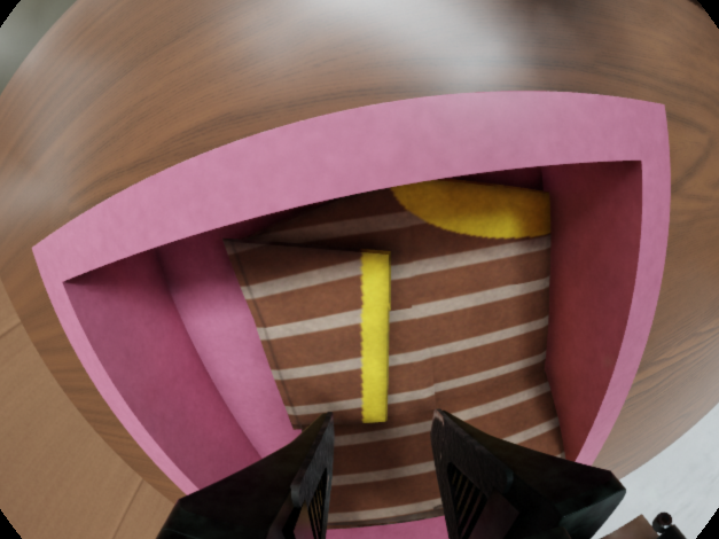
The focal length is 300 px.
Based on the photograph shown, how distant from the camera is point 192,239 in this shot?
0.157 meters

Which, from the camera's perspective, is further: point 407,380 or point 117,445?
point 117,445

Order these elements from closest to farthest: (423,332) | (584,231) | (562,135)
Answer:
(562,135) → (584,231) → (423,332)

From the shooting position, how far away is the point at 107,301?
4.51 inches

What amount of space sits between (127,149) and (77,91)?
86 millimetres

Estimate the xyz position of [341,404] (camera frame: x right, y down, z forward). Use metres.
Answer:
(-0.011, 0.078, 0.161)

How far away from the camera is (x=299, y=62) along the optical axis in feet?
0.418

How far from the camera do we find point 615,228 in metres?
0.090

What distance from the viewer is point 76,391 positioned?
0.230 m

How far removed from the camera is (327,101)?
0.135 meters

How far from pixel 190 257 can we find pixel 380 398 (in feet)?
0.460

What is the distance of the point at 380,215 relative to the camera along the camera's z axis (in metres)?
0.139

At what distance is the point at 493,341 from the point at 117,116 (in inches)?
11.07

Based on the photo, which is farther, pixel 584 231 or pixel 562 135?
pixel 584 231

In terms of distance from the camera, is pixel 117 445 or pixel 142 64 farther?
pixel 117 445

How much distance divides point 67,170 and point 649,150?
344 mm

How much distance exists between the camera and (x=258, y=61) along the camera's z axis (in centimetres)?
12.7

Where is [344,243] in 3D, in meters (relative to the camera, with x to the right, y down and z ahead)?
(-0.007, -0.012, 0.144)

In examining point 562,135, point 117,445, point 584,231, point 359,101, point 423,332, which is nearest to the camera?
point 562,135

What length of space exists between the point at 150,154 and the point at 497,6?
22.5 cm

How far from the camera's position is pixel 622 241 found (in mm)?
87

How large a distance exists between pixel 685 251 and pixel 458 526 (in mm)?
300

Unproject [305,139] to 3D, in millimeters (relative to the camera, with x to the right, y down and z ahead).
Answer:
(-14, -33, 70)
